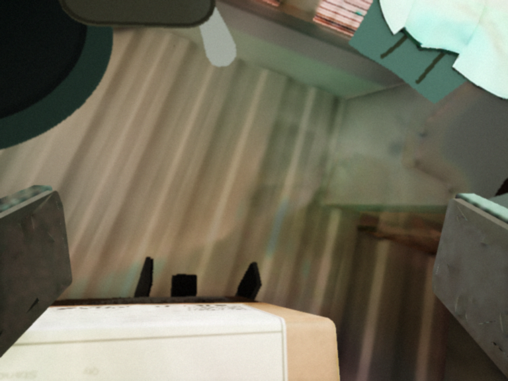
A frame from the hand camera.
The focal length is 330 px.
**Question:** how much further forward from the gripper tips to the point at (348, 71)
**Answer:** 18.0 cm.

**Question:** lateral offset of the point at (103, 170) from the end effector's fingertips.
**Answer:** 8.5 cm left.

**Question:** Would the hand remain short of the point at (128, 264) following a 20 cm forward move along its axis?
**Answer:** No.

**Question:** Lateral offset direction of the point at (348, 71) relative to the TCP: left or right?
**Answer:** Right.

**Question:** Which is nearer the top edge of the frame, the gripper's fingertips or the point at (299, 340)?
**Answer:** The gripper's fingertips.

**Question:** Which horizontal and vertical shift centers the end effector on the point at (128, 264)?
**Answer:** 6.7 cm left, then 5.4 cm down.

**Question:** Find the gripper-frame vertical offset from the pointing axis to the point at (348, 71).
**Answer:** 4.6 cm up.

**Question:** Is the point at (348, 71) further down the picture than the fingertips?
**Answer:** No.

